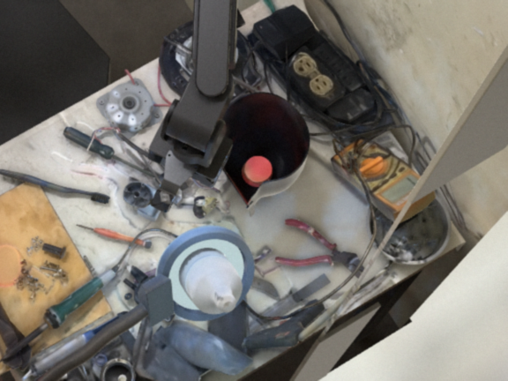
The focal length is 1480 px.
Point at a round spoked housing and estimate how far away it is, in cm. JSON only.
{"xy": [137, 200], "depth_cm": 227.5}
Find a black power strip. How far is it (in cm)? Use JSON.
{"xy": [314, 80], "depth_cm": 230.6}
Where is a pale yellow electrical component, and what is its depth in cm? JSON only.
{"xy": [210, 204], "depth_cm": 226.7}
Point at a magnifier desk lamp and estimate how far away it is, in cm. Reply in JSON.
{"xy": [223, 263], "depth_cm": 195.8}
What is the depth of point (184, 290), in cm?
198.5
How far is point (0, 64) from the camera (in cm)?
282.1
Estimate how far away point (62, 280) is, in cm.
223.9
